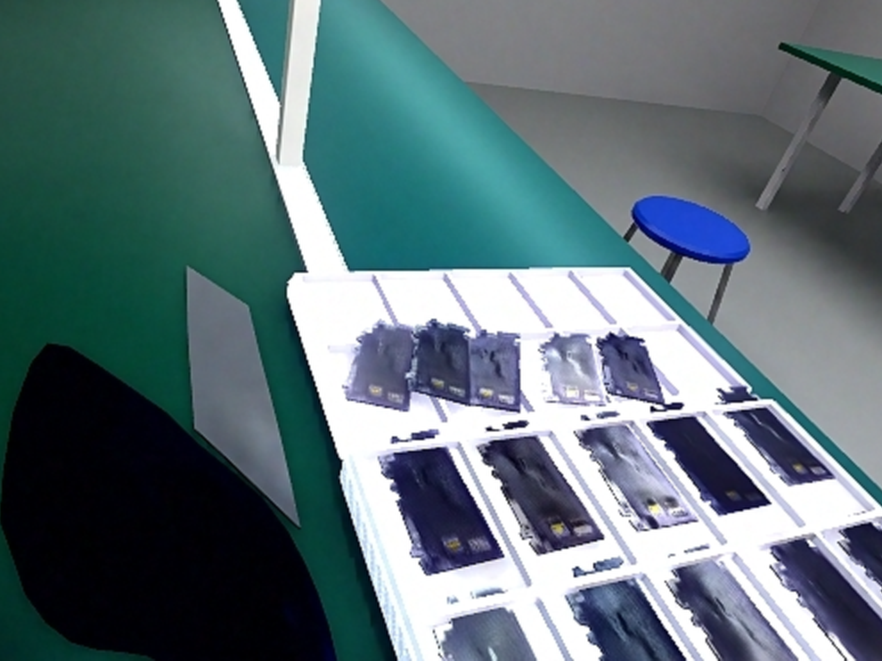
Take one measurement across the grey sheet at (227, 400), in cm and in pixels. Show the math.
Real span ≈ 6.1 cm
Endpoints: (192, 409), (268, 391)
Span in the image = √((268 - 192)² + (409 - 391)²) = 78 px
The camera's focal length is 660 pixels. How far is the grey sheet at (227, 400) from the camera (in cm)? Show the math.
Depth = focal length · real span / span in the image = 660 · 6.1 / 78 = 51.6 cm
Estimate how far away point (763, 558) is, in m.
0.470
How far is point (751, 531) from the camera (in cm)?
48.9
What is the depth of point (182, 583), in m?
0.395
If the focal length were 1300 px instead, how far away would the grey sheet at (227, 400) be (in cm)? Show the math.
Depth = focal length · real span / span in the image = 1300 · 6.1 / 78 = 101.7 cm
